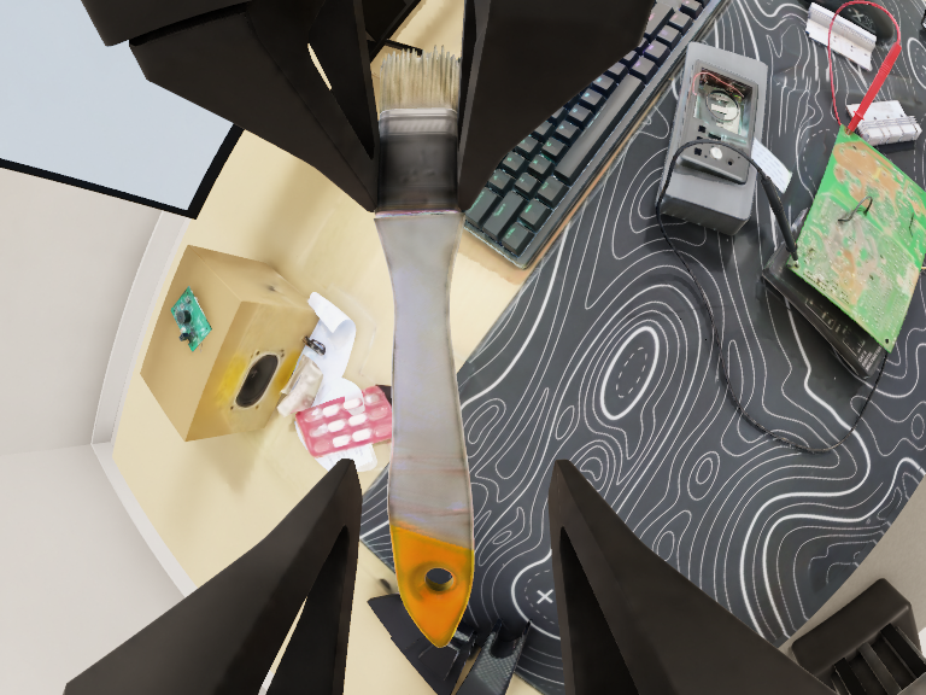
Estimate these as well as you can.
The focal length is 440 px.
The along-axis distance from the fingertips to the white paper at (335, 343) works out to 0.287 meters.
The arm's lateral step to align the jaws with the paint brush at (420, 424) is 0.009 meters to the left.
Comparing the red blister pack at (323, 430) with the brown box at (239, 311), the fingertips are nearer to the brown box.
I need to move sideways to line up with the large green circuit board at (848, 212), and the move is 0.285 meters to the right.
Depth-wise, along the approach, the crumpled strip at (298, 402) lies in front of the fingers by 0.248 meters.
